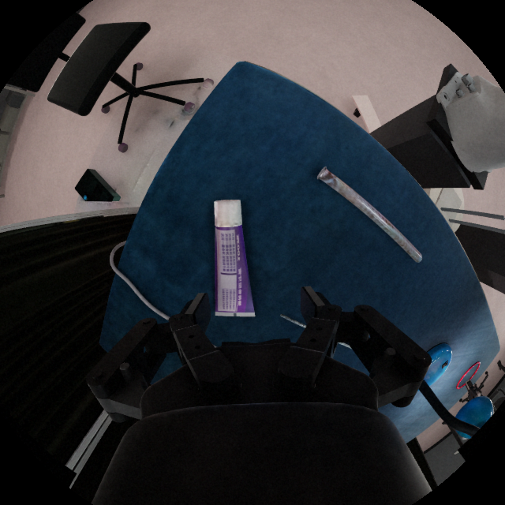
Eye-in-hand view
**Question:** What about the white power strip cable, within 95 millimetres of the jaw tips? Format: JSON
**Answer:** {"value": false}

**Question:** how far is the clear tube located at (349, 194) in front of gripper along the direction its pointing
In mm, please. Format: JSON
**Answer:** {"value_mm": 92}

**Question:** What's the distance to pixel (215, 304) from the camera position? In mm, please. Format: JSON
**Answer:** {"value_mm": 277}

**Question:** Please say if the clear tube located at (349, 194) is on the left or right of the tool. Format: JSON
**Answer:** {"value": "right"}

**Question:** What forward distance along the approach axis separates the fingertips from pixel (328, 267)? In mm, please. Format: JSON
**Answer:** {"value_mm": 113}

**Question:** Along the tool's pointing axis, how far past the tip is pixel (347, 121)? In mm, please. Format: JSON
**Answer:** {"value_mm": 103}

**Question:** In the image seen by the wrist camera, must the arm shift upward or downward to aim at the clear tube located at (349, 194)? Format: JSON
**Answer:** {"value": "up"}

